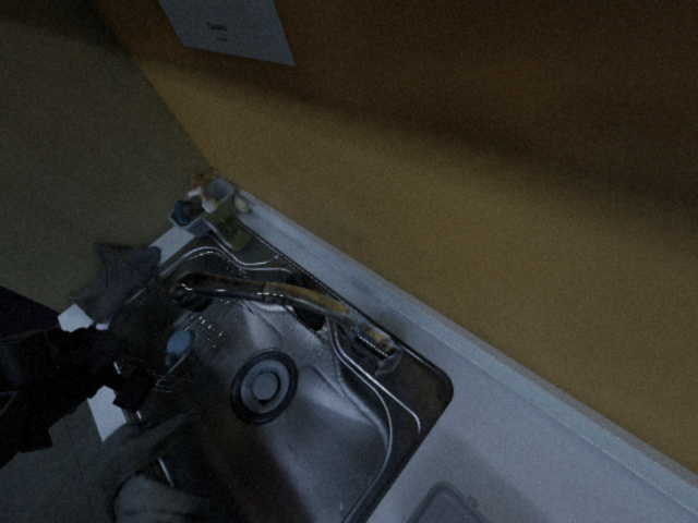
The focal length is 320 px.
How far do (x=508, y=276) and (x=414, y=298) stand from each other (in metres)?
0.258

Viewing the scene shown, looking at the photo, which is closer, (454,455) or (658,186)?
(658,186)

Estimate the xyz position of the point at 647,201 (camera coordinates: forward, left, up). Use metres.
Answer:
(0.203, -0.191, 0.039)

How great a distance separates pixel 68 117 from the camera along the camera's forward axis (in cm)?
74.6

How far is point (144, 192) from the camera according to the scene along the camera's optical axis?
93.3 centimetres

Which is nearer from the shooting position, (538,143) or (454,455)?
(538,143)

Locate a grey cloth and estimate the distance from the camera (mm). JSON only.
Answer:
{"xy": [119, 281], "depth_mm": 910}

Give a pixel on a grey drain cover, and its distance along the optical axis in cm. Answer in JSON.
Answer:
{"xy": [272, 387], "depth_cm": 85.6}

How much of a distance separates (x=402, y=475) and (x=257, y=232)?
2.250ft

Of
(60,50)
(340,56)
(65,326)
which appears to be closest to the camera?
(340,56)

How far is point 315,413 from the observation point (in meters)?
0.782

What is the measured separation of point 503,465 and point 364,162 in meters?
0.486

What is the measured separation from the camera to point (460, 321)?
0.536m

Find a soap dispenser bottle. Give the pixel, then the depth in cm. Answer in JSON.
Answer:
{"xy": [213, 208], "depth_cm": 78.3}

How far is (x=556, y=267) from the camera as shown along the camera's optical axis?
29.7cm

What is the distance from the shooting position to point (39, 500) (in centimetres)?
149.4

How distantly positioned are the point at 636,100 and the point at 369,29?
19.0 cm

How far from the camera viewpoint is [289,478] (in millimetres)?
709

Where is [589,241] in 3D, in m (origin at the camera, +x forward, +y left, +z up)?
(0.253, -0.192, 0.016)

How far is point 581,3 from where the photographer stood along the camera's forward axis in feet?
0.523
